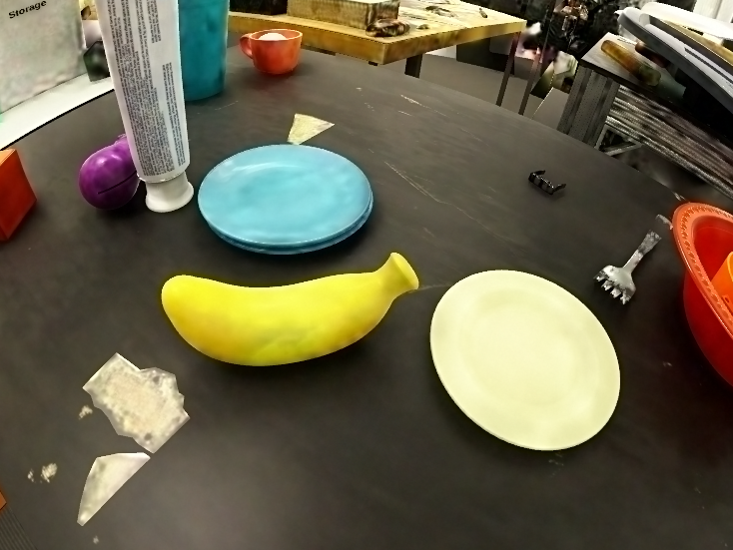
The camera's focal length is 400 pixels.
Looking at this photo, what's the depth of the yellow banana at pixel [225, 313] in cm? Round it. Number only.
13

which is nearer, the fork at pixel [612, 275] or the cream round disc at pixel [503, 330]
cream round disc

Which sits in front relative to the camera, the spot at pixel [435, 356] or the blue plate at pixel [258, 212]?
spot at pixel [435, 356]

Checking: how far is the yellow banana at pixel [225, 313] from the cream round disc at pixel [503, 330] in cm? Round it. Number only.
12

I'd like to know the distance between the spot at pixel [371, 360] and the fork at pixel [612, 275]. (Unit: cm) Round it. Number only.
16

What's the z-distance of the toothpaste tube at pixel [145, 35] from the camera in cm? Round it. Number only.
14

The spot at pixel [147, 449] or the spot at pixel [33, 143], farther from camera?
spot at pixel [33, 143]

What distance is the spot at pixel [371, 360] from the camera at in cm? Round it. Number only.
16

